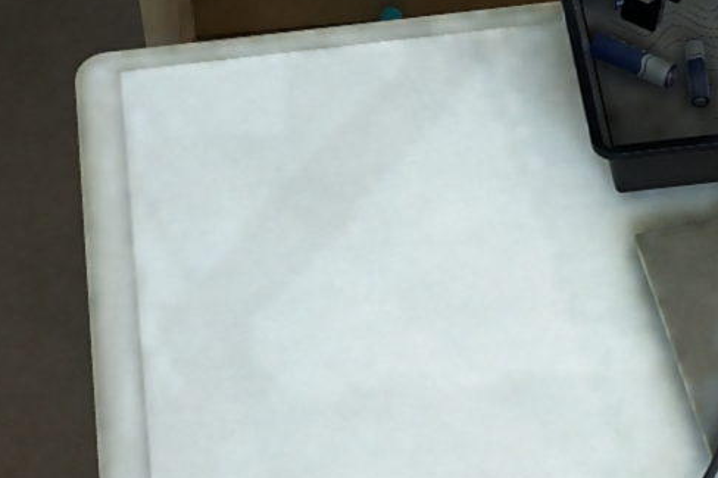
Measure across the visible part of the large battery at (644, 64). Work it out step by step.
Actual size ≈ 5.1 cm
Opposite edges: (591, 42), (675, 78)
Size in pixels = √((675 - 591)² + (78 - 42)²) = 91 px
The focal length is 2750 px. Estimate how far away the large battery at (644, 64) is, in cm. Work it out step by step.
Depth = focal length · actual size / size in pixels = 2750 · 5.1 / 91 = 154.1 cm
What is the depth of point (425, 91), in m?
1.493
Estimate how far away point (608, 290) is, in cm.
140.7
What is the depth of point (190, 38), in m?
1.631
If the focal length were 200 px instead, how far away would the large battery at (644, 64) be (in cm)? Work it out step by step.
Depth = focal length · actual size / size in pixels = 200 · 5.1 / 91 = 11.2 cm
